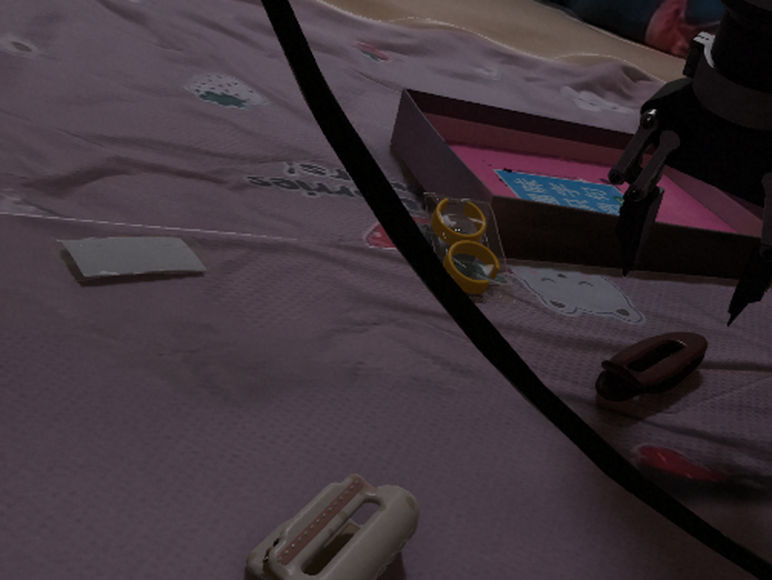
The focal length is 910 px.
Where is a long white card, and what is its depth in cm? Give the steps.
Location: (185, 256)
Endpoints: (58, 259), (208, 256)
Span in pixels = √((208 - 58)² + (259 - 256)²) = 150 px
Real span ≈ 8.6 cm
Depth = focal length · real span / span in pixels = 910 · 8.6 / 150 = 52.2 cm
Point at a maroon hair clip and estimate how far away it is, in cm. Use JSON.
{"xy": [629, 362], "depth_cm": 53.2}
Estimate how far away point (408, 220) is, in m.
0.170
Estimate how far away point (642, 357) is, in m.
0.566
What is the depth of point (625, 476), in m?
0.180
